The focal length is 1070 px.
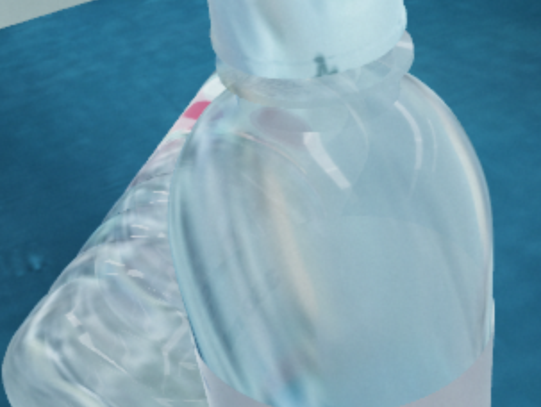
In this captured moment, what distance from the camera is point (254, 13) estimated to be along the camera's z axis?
15.2 centimetres

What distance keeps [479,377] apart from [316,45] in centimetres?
7.0

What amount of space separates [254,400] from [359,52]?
6.3 cm

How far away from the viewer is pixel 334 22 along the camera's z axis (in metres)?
0.152

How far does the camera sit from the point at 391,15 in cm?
15.8

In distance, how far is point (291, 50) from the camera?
154 millimetres

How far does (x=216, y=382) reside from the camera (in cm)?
18.9

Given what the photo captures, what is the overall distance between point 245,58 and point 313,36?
0.038 feet

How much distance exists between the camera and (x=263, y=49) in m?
0.155

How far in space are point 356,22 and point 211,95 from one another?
21.3 cm

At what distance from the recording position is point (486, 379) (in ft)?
0.630

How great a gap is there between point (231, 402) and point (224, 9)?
0.232 feet

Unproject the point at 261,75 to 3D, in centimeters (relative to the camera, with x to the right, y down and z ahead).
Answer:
(-0.1, -1.9, 15.8)

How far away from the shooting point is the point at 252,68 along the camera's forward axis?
158mm

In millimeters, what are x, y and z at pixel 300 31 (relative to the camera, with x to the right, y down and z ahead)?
(4, -24, 152)

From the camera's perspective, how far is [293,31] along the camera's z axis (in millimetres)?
152

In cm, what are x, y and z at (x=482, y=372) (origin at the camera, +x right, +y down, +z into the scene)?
(3.7, 3.0, 18.8)
